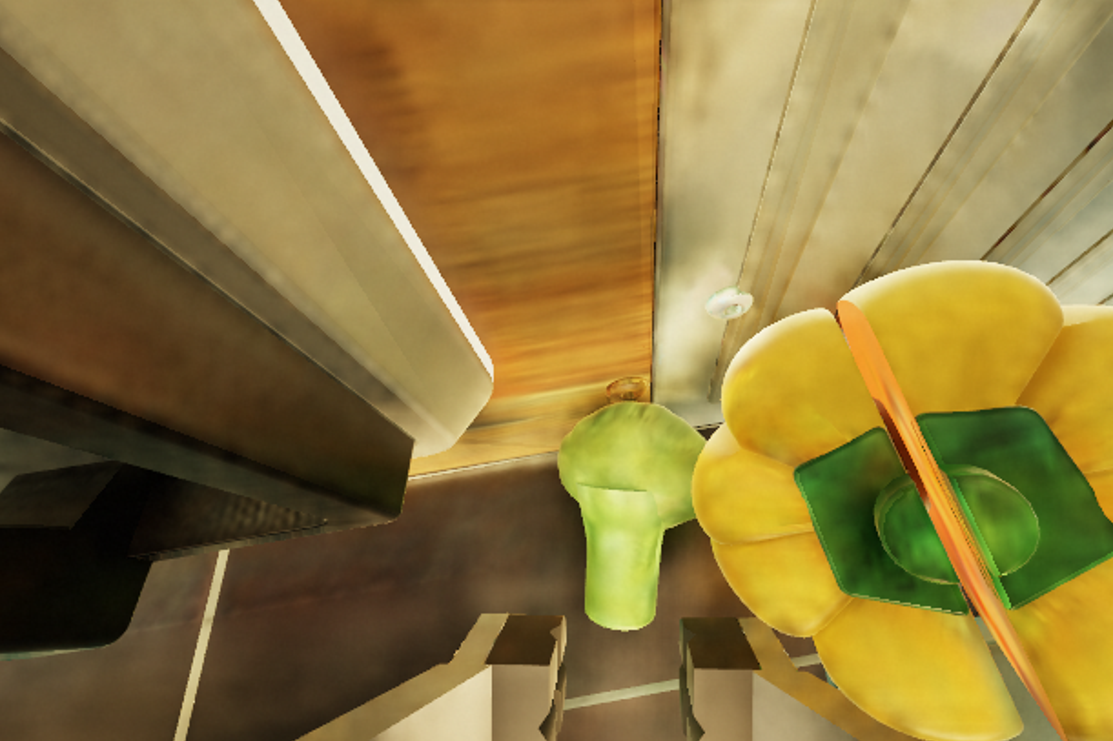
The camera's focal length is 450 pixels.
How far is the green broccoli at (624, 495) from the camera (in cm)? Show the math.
True span ≈ 4.0 cm
Endpoints: (606, 626), (638, 402)
Apparent span = √((638 - 606)² + (626 - 402)²) = 226 px
Depth = focal length × true span / apparent span = 450 × 4.0 / 226 = 8.0 cm
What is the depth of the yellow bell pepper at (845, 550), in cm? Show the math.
True span ≈ 2.0 cm
Endpoints: (739, 598), (928, 514)
Apparent span = √((928 - 739)² + (598 - 514)²) = 207 px
Depth = focal length × true span / apparent span = 450 × 2.0 / 207 = 4.3 cm
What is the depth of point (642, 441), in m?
0.077
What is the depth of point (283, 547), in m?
0.102
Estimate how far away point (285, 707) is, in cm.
8.8
